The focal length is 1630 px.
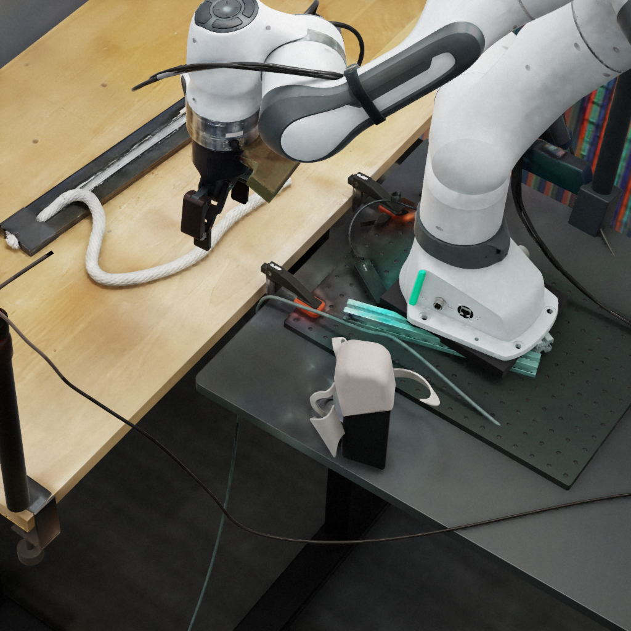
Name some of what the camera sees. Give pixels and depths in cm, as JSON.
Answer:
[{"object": "white flexible rope", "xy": [233, 216], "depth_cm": 238.9}, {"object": "headset", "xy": [373, 373], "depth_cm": 196.8}]

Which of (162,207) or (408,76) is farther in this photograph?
(162,207)

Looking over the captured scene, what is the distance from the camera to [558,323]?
89.94 inches

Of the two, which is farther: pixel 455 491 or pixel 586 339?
pixel 586 339

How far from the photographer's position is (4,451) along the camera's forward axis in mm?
1967

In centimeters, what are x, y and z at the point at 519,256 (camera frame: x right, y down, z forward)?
(27.5, -8.0, 219.3)

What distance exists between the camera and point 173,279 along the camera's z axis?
2331mm

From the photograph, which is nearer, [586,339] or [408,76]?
[408,76]

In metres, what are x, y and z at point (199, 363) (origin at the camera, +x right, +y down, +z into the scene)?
(-0.224, 0.094, 3.159)

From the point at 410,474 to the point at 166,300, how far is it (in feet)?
1.46

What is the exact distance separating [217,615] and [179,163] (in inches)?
32.36

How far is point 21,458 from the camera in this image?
1994mm

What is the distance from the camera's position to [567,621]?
9.309 feet

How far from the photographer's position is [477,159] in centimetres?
191.9

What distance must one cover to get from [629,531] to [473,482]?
0.21 metres

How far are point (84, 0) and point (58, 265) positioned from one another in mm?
772

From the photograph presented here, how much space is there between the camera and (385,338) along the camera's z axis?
2.25 metres

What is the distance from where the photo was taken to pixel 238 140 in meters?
1.87
